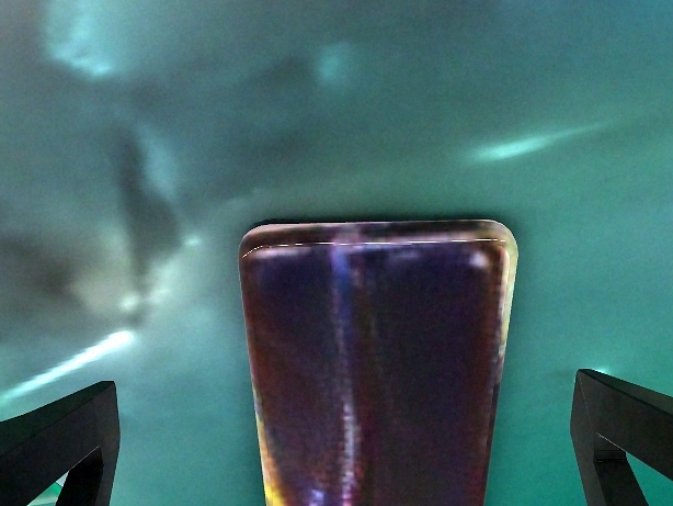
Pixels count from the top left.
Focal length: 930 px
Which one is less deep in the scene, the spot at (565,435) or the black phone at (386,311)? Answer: the black phone at (386,311)
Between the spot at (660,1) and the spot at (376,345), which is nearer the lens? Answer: the spot at (660,1)
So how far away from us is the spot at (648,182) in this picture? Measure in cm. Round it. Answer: 23 cm
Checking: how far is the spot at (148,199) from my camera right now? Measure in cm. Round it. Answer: 23 cm
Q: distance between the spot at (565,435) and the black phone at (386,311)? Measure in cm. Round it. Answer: 9 cm
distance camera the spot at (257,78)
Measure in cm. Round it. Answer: 21 cm
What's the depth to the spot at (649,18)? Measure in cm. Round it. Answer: 20 cm
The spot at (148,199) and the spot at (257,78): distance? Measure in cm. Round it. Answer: 4 cm
